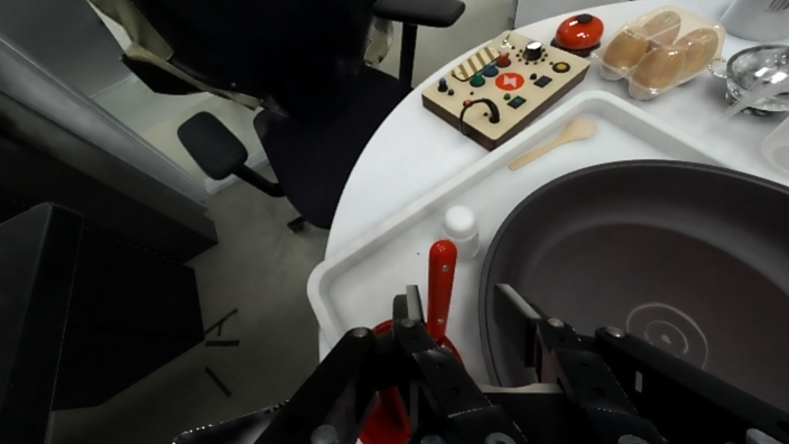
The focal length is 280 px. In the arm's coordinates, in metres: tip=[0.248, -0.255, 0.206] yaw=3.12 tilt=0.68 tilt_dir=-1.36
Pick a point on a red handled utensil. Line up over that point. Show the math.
Red handled utensil: at (445, 269)
Where the gripper would land: (455, 331)
Gap right in the picture ≈ -0.002 m
Gap up in the picture ≈ 0.019 m
Picture right, in the arm's axes = (cos(yaw), sin(yaw)) = (cos(3.12), sin(3.12)) = (-1.000, 0.022)
Picture up, in the arm's axes = (-sin(yaw), cos(yaw)) = (-0.022, -1.000)
Move = gap right * picture right + gap up * picture up = -0.002 * (-1.000, 0.022) + 0.019 * (-0.022, -1.000) = (0.002, -0.019) m
Target = tip + move = (0.248, -0.255) + (0.002, -0.019) = (0.250, -0.274) m
Length of the move = sqrt(0.002^2 + (-0.019)^2) = 0.019 m
Lined up before the move (within 0.02 m)? 0.019 < 0.02, so yes
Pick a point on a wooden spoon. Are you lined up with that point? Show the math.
Wooden spoon: at (572, 132)
Where the gripper would land: (455, 331)
Gap right in the picture ≈ 0.180 m
Gap up in the picture ≈ 0.232 m
Picture right, in the arm's axes = (cos(yaw), sin(yaw)) = (cos(3.12), sin(3.12)) = (-1.000, 0.022)
Picture up, in the arm's axes = (-sin(yaw), cos(yaw)) = (-0.022, -1.000)
Move = gap right * picture right + gap up * picture up = 0.180 * (-1.000, 0.022) + 0.232 * (-0.022, -1.000) = (-0.185, -0.228) m
Target = tip + move = (0.248, -0.255) + (-0.185, -0.228) = (0.063, -0.483) m
Length of the move = sqrt((-0.185)^2 + (-0.228)^2) = 0.294 m
Lined up (within 0.02 m)? 0.294 >= 0.02, so no
